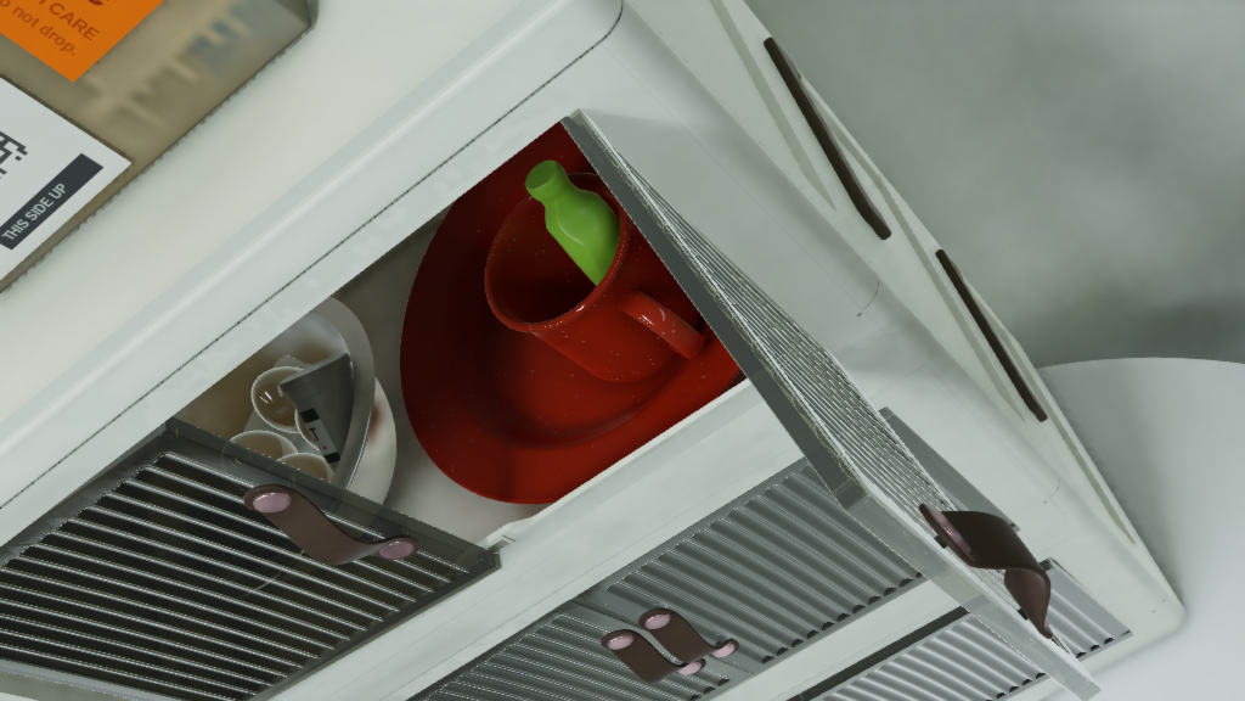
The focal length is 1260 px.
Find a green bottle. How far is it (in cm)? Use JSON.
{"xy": [590, 233], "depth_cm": 60.4}
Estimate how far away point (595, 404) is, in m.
0.68
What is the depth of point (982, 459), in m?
0.68
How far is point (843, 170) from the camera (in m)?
0.65
